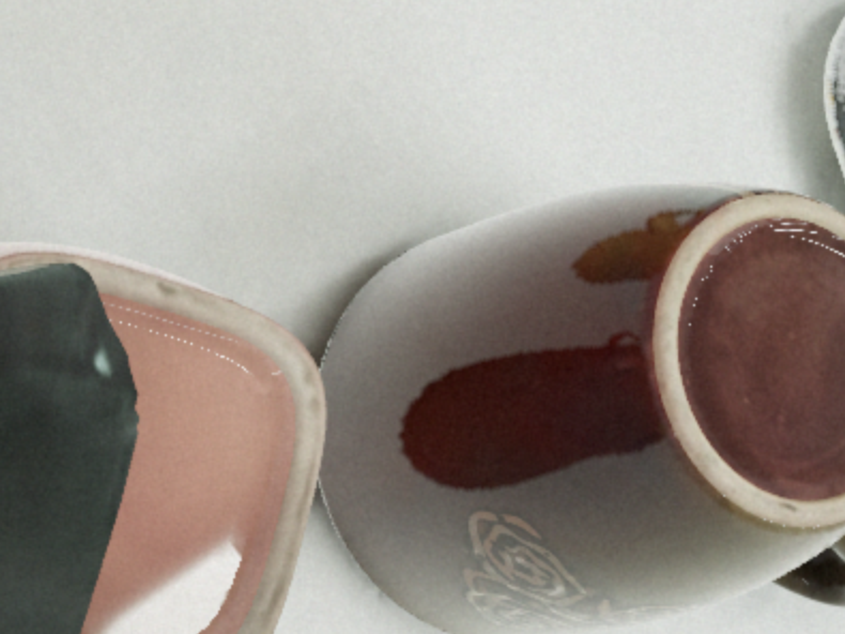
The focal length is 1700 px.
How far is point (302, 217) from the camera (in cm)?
27.8
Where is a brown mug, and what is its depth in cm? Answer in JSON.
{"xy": [514, 384], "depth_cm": 21.9}
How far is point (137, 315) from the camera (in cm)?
17.4
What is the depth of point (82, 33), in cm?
26.9
